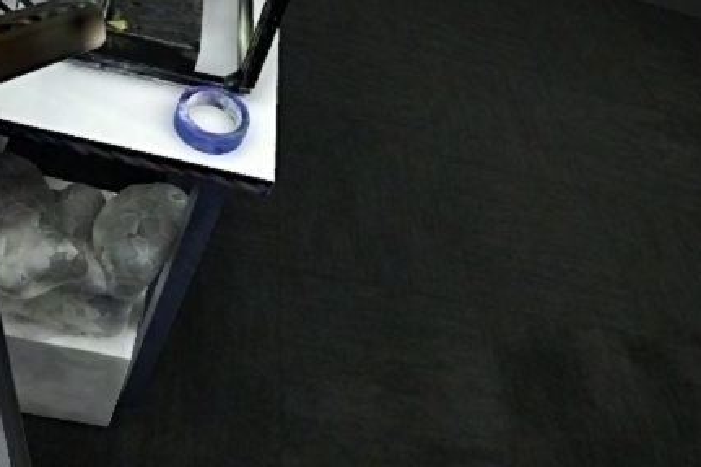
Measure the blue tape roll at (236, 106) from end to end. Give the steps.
True size ≈ 9.9 cm
Edges: (176, 108), (246, 131)
Size in the image = √((246 - 176)² + (131 - 108)²) = 74 px
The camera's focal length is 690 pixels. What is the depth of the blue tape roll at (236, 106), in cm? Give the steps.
Distance = focal length × true size / size in the image = 690 × 9.9 / 74 = 92.3 cm
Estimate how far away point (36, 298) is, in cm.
120.3
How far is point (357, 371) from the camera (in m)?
1.769
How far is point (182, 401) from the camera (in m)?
1.587
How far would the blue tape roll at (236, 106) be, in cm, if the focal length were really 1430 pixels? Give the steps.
Distance = focal length × true size / size in the image = 1430 × 9.9 / 74 = 191.3 cm
